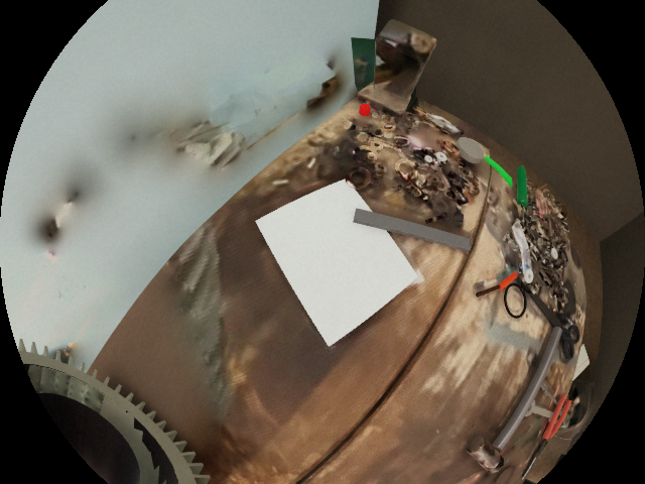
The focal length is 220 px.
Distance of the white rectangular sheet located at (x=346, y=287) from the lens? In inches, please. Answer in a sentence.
The white rectangular sheet located at (x=346, y=287) sits 10.3 in from the camera.
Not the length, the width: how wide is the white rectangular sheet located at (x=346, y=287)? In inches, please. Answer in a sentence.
The physical width of the white rectangular sheet located at (x=346, y=287) comes out to 5.4 in.
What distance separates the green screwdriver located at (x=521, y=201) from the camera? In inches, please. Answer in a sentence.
Looking through the camera, the green screwdriver located at (x=521, y=201) is about 11.7 in away.
